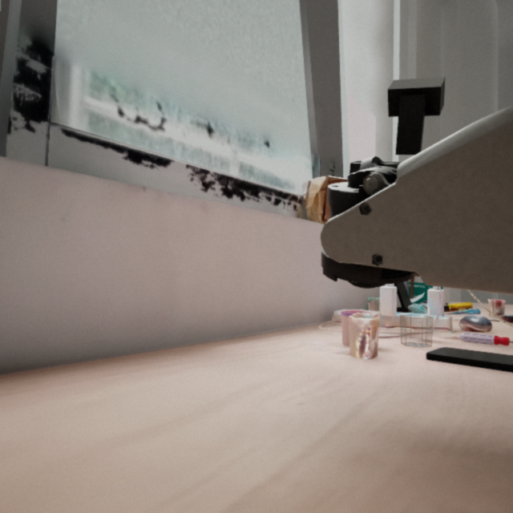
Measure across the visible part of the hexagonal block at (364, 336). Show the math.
Actual size ≈ 3.5 cm
Endpoints: (349, 335), (378, 337)
Apparent size = sqrt((378 - 349)^2 + (337 - 335)^2) = 29 px
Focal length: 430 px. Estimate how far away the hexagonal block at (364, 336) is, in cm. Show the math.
Depth = focal length * actual size / apparent size = 430 * 3.5 / 29 = 51.9 cm
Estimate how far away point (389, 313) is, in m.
0.846
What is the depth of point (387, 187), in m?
0.233
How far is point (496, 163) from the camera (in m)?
0.197
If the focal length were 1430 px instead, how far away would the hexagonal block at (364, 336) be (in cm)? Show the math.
Depth = focal length * actual size / apparent size = 1430 * 3.5 / 29 = 172.6 cm
